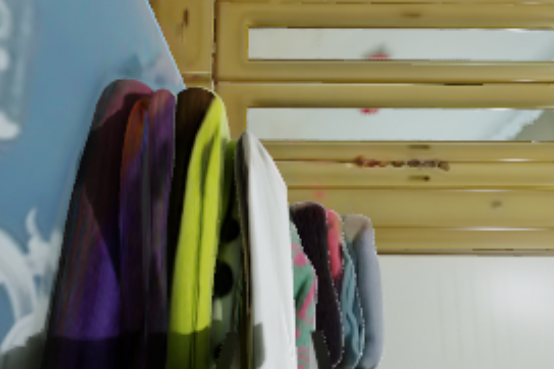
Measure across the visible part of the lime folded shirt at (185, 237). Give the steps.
Real size ≈ 2.8 cm
Edge pixels: (167, 236), (217, 240)
Size in the image = √((217 − 167)² + (240 − 236)²) = 50 px
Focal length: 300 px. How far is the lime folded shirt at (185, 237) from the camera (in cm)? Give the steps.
Depth = focal length × real size ÷ size in the image = 300 × 2.8 ÷ 50 = 16.8 cm
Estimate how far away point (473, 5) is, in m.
1.086
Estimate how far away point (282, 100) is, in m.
1.042
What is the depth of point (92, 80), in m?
0.189
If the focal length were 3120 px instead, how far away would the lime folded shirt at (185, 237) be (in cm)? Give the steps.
Depth = focal length × real size ÷ size in the image = 3120 × 2.8 ÷ 50 = 174.7 cm
